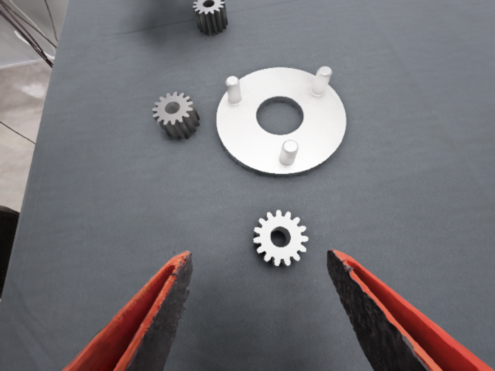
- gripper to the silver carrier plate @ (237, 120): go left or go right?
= left
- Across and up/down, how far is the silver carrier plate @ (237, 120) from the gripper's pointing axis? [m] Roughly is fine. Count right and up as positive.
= (-0.02, 0.07)
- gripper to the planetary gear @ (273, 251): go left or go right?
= right
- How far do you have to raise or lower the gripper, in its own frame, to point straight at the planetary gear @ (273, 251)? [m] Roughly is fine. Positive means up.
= -0.02
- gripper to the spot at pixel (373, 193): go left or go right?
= right
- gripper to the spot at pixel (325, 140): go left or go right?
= right
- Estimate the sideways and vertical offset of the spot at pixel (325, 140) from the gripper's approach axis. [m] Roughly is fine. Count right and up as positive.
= (0.07, 0.05)
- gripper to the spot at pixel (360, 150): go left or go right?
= right
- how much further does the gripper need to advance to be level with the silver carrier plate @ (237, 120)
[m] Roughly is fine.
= 0.14
